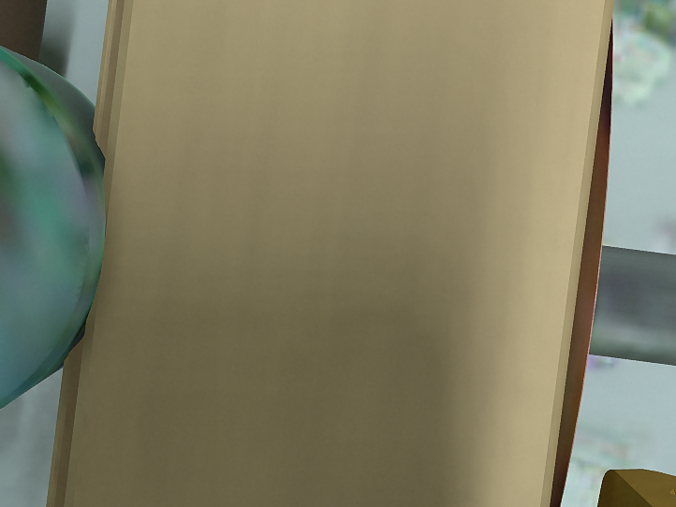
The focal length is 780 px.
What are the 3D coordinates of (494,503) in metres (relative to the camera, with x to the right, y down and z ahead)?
(0.018, 0.028, 0.089)

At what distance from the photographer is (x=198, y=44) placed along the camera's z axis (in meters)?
0.09

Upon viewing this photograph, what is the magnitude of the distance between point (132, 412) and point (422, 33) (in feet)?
0.18

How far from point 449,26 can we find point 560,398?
44mm

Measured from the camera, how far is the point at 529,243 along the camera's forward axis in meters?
0.09

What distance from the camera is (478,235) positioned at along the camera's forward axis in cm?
8.9

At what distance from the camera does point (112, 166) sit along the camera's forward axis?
0.293 feet

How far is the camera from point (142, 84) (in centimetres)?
8.9

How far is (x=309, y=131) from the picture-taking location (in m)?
0.09

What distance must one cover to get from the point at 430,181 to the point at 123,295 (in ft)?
0.12

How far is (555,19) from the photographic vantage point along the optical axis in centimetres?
8.8

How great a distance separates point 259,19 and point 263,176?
0.70 inches

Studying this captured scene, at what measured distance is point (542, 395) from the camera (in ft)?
0.29

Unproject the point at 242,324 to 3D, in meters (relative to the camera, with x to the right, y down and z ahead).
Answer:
(-0.011, 0.008, 0.089)

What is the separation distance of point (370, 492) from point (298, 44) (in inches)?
2.03

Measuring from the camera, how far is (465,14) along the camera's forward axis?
0.09 metres

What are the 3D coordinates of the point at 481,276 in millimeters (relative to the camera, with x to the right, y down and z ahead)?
(16, 3, 89)
